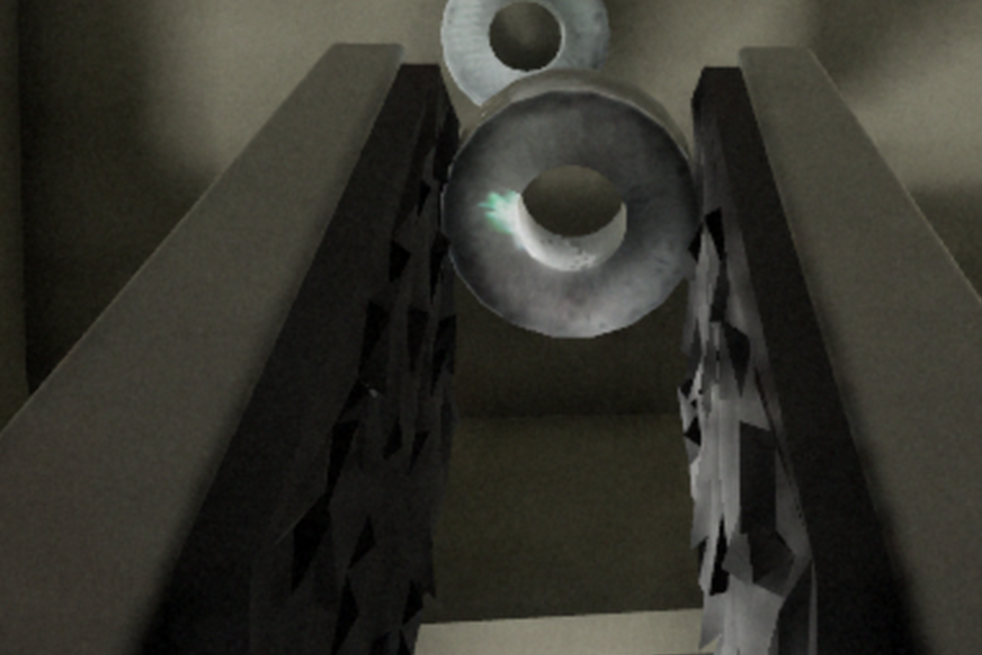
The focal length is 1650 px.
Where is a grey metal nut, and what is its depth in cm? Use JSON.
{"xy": [527, 143], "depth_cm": 8.5}
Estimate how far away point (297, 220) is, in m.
0.062
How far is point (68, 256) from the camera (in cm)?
12.7
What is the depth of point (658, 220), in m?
0.087
